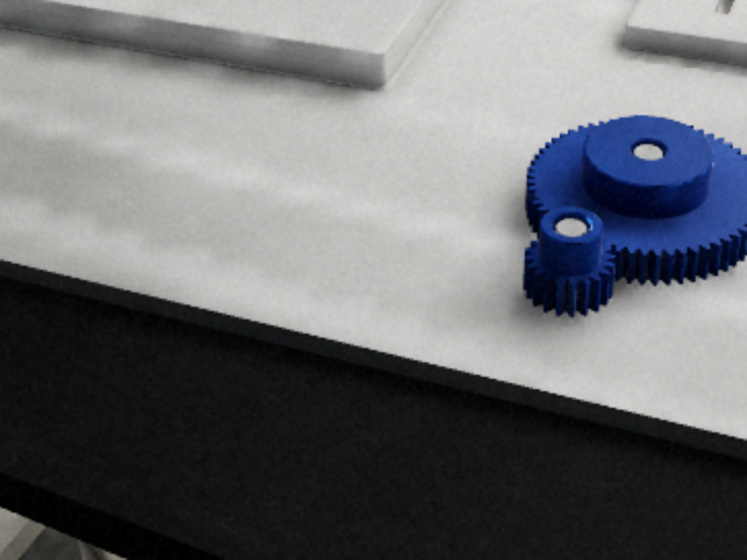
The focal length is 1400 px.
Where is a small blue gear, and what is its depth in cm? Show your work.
Pixel: (591, 272)
Endpoints: (568, 205), (568, 315)
Span in pixels = 315 - 205 = 110 px
Real span ~ 2.7 cm
Distance from the camera = focal length * real span / span in pixels = 1400 * 2.7 / 110 = 34.4 cm
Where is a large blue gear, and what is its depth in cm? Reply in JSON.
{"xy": [715, 213], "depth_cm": 36.1}
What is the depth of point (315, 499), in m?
0.311
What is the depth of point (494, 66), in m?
0.447
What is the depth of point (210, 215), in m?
0.390
